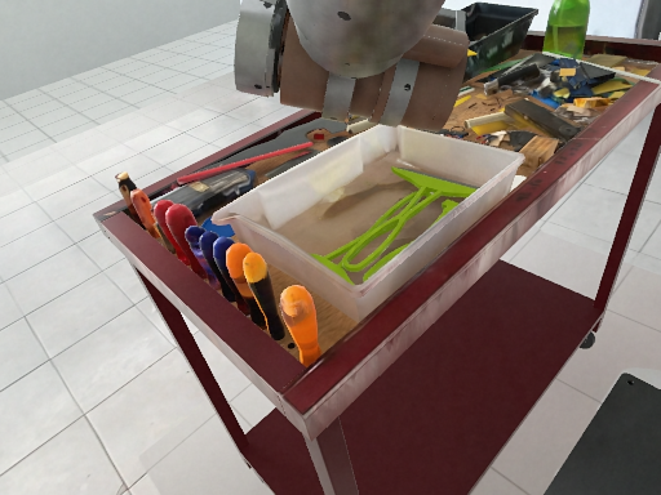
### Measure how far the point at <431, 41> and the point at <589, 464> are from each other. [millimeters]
816

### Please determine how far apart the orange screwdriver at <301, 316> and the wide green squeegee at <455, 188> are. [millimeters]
336

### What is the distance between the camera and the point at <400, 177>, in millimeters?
674

